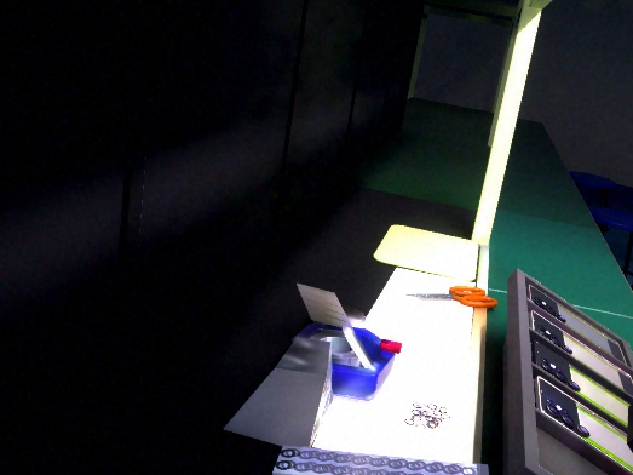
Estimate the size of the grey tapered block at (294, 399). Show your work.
Physical span ≈ 11.4 cm
Edges: (264, 440), (331, 351)
Span in pixels = √((331 − 264)² + (440 − 351)²) = 111 px
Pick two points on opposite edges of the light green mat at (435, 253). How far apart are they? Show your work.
Physical span ≈ 19.9 cm
Edges: (381, 241), (476, 262)
Span in pixels = √((476 − 381)² + (262 − 241)²) = 97 px
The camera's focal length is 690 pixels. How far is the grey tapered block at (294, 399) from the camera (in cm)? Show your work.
Depth = focal length × physical span / span in pixels = 690 × 11.4 / 111 = 70.9 cm
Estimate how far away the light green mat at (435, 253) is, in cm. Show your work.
Depth = focal length × physical span / span in pixels = 690 × 19.9 / 97 = 141.6 cm
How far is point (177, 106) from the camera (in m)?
0.813
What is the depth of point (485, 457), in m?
0.764
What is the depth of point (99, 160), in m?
0.671
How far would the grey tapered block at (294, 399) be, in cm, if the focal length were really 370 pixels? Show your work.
Depth = focal length × physical span / span in pixels = 370 × 11.4 / 111 = 38.0 cm
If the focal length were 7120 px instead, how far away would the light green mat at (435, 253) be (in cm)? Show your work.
Depth = focal length × physical span / span in pixels = 7120 × 19.9 / 97 = 1460.7 cm
